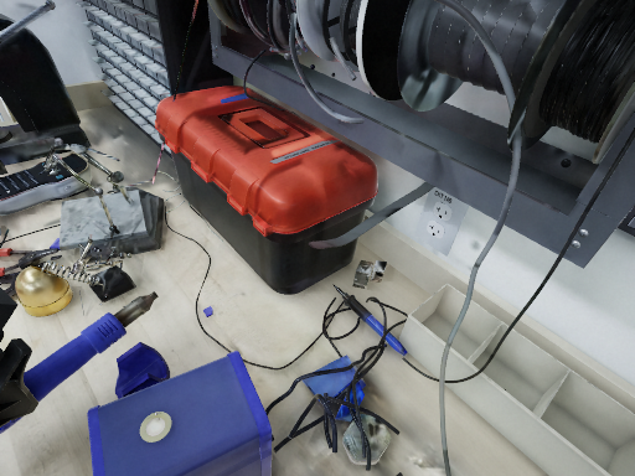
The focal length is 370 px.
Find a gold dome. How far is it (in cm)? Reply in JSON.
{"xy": [45, 310], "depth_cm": 57.1}
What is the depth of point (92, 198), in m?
0.764
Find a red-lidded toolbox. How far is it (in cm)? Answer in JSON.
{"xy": [244, 192], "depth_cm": 53.7}
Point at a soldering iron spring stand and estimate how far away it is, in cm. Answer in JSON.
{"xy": [106, 291], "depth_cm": 60.5}
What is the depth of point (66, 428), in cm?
46.1
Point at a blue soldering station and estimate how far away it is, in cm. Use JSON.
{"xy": [228, 435], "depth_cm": 34.0}
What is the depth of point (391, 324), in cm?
62.7
